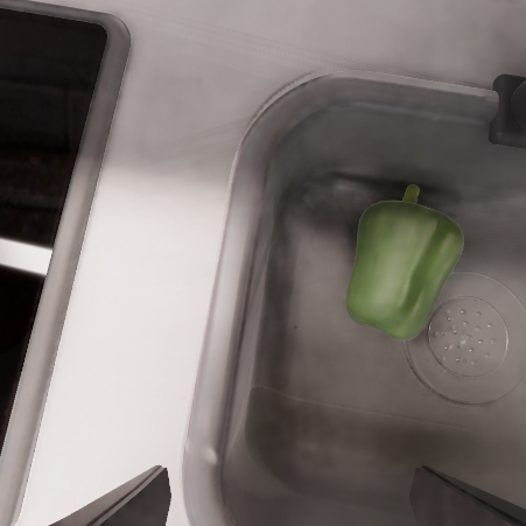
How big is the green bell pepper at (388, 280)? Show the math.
Actual span ≈ 5.5 cm
Edge pixels: (366, 326), (425, 206)
Span in pixels = √((425 - 366)² + (326 - 206)²) = 134 px
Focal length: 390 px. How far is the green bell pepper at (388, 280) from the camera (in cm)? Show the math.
Depth = focal length × actual span / span in pixels = 390 × 5.5 / 134 = 16.0 cm
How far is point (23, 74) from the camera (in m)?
0.15
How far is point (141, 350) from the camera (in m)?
0.14
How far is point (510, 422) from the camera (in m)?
0.19
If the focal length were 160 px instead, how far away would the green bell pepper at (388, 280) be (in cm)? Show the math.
Depth = focal length × actual span / span in pixels = 160 × 5.5 / 134 = 6.6 cm
